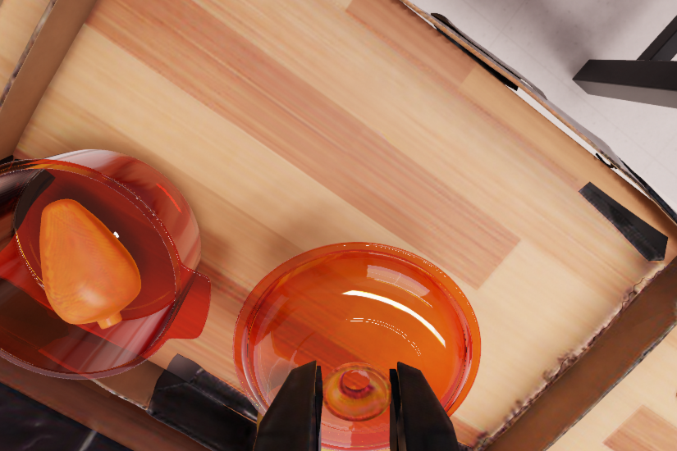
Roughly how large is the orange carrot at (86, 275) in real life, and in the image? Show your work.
Real size ~ 4.2 cm
Endpoints: (40, 229), (120, 309)
Apparent size = sqrt((120 - 40)**2 + (309 - 229)**2) = 113 px
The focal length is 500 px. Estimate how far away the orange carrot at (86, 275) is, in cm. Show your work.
Distance from the camera = focal length * real size / apparent size = 500 * 4.2 / 113 = 18.6 cm
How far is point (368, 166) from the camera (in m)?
0.207
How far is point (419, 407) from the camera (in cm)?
13.9
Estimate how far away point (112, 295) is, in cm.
18.8
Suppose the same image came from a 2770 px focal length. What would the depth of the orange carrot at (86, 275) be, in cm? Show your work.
Distance from the camera = focal length * real size / apparent size = 2770 * 4.2 / 113 = 103.0 cm
